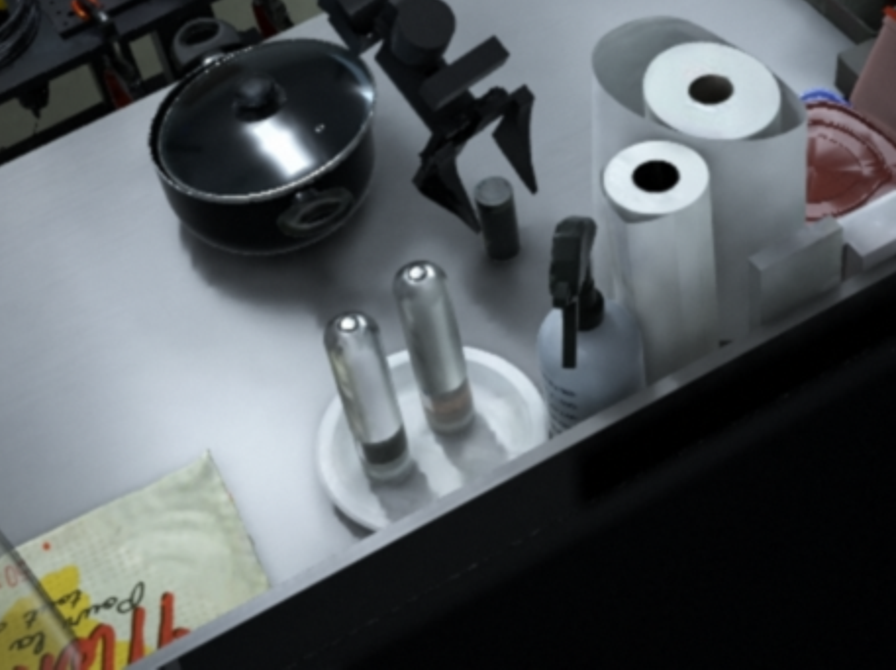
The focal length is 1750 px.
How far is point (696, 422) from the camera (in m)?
1.647
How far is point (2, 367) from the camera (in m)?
1.877
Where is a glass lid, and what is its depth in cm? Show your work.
Pixel: (259, 110)
Endpoints: (166, 172), (370, 70)
Apparent span = sqrt((370 - 166)^2 + (172 - 70)^2) = 228 px
Real span ≈ 24.6 cm
Depth = focal length * real span / apparent span = 1750 * 24.6 / 228 = 188.8 cm
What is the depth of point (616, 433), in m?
1.594
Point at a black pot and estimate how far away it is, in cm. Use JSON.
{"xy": [295, 216], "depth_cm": 179.8}
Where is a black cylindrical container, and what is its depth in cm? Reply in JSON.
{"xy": [500, 239], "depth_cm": 183.1}
